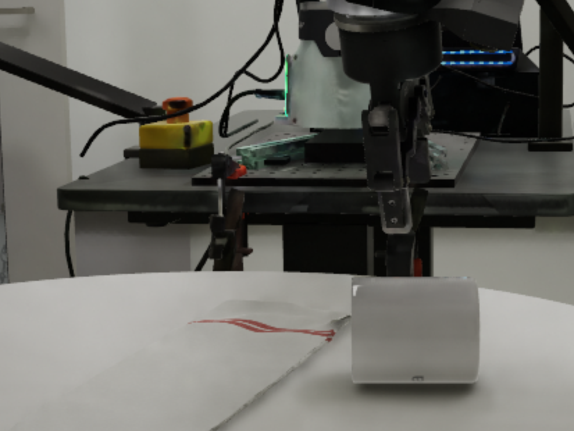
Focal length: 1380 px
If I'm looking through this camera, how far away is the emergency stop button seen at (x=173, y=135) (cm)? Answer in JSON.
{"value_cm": 175.2}
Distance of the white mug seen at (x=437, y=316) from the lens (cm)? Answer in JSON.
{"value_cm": 103.1}
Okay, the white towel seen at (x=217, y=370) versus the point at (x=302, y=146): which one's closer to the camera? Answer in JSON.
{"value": "white towel seen at (x=217, y=370)"}
